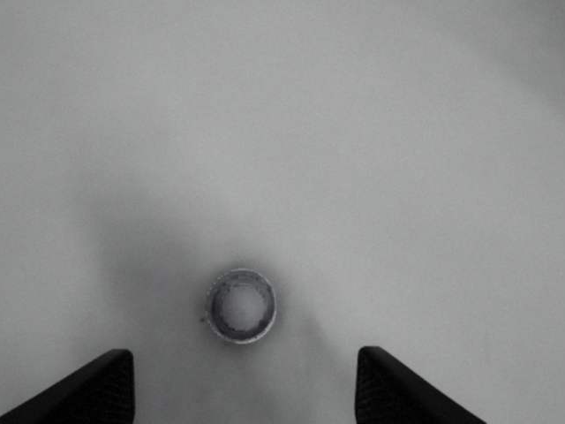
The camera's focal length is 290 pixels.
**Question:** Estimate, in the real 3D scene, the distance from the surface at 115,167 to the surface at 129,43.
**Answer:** 11.7 cm.

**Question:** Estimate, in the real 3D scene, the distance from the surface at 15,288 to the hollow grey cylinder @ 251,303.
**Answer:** 11.4 cm.

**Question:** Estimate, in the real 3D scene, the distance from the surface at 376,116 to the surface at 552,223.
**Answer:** 11.2 cm.

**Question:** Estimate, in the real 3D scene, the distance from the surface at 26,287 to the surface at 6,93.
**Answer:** 14.6 cm.

